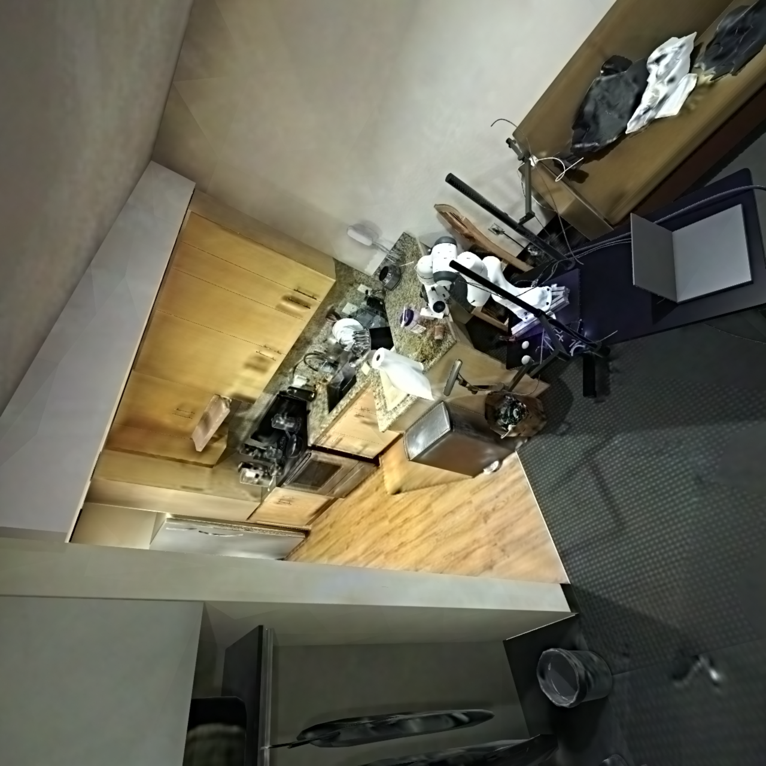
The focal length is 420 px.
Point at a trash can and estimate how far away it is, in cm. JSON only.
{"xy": [470, 435], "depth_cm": 284.0}
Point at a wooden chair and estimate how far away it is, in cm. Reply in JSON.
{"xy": [480, 246], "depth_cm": 313.4}
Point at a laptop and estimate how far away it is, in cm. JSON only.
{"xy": [713, 246], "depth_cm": 162.8}
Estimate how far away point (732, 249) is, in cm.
156.9
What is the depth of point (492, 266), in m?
2.051
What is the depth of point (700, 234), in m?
1.680
